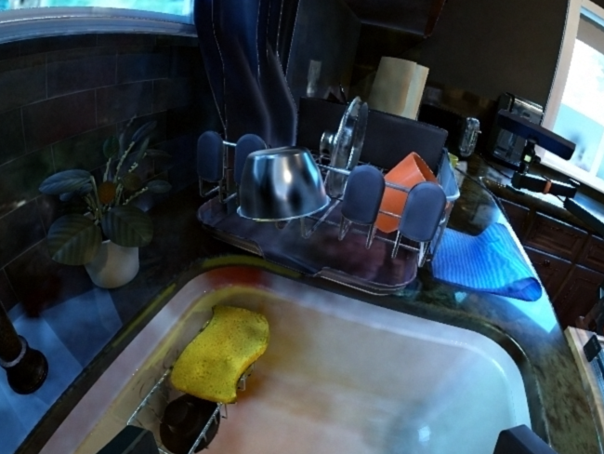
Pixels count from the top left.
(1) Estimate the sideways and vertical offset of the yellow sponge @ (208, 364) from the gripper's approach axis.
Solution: 12.4 cm to the left; 7.5 cm down
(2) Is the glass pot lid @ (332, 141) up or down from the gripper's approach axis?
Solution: up
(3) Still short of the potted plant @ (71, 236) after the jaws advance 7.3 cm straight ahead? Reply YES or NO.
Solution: YES
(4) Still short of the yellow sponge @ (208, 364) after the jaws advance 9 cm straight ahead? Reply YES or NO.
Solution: YES
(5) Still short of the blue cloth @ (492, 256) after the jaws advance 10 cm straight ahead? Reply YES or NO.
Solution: YES
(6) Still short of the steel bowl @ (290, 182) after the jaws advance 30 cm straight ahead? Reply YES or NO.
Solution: NO
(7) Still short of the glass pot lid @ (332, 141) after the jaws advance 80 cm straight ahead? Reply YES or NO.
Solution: NO
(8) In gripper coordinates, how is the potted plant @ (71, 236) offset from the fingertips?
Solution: 20.9 cm to the left; 5.8 cm up; 11.5 cm forward
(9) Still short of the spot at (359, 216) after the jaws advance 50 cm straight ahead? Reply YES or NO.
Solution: NO
